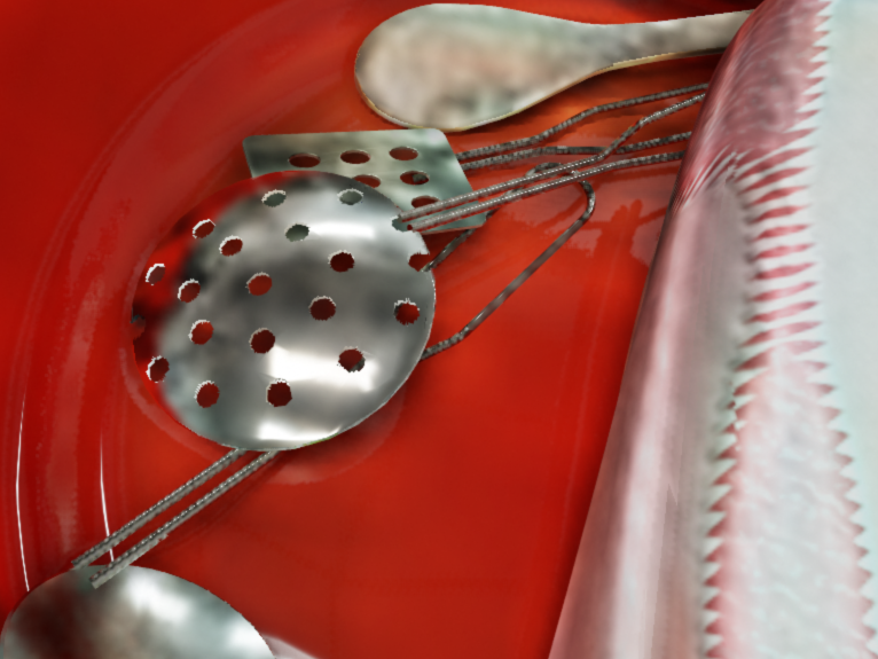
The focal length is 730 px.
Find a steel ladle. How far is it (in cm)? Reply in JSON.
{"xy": [147, 648], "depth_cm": 9.1}
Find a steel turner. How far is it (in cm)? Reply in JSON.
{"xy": [447, 169], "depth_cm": 13.0}
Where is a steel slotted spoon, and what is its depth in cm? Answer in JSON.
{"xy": [259, 422], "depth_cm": 9.9}
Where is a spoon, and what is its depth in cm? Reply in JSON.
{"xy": [473, 48], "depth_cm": 13.7}
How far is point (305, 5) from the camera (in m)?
0.131
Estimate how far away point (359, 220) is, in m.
0.108
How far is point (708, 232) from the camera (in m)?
0.101
